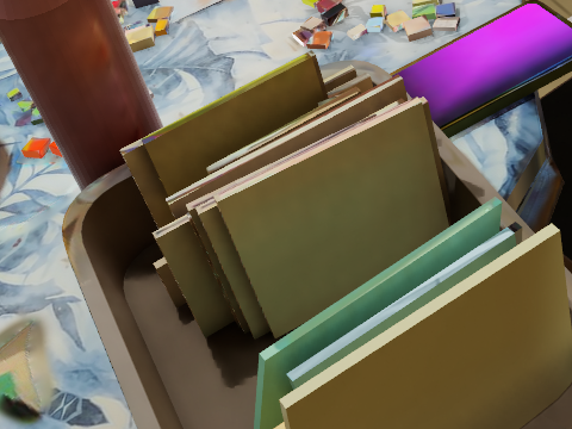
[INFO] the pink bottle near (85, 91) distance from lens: 28 inches
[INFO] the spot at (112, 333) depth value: 26 inches
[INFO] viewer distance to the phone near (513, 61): 32 inches
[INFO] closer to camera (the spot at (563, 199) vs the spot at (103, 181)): the spot at (103, 181)
